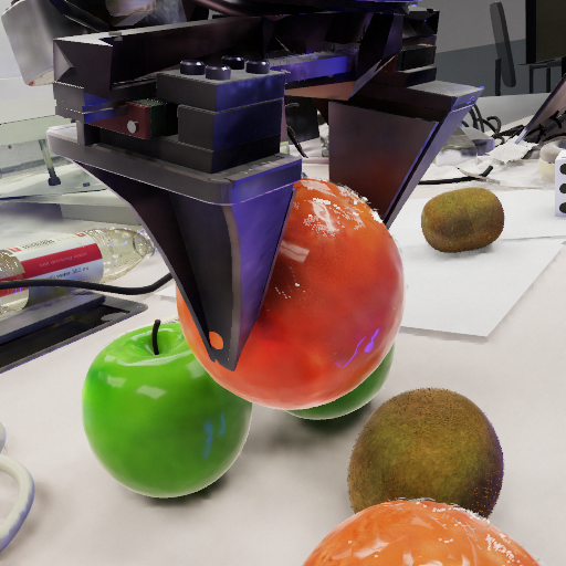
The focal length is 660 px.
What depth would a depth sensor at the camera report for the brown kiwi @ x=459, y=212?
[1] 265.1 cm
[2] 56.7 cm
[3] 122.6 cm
2
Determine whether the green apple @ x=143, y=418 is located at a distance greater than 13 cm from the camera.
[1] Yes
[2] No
1
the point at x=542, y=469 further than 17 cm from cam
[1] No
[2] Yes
2
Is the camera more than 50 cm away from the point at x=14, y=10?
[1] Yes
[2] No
2
